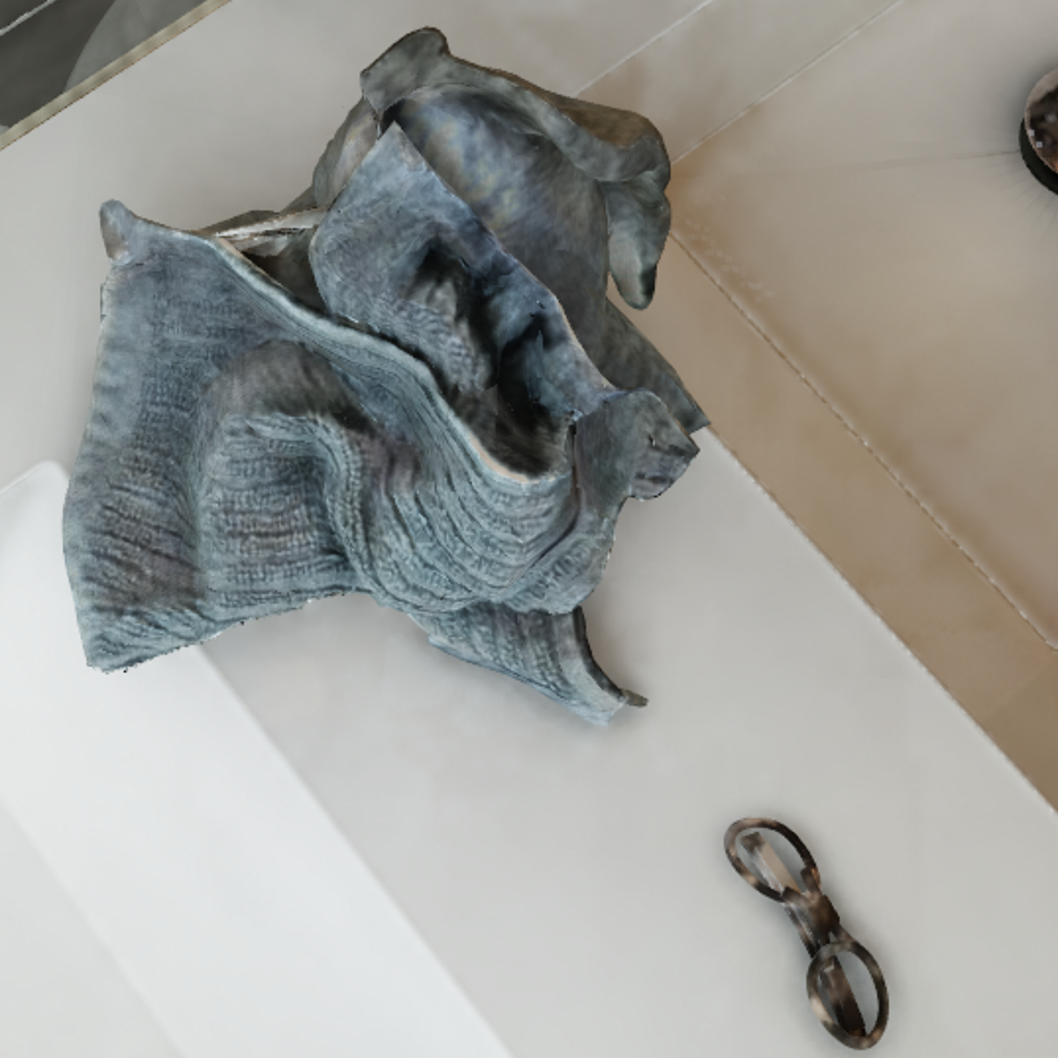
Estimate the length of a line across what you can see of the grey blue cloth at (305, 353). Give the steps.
Real size ≈ 21.8 cm
Edges: (98, 332), (690, 394)
Size in the image = √((690 − 98)² + (394 − 332)²) = 595 px
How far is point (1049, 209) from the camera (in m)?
0.947
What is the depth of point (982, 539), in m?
0.885
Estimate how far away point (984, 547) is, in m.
0.884
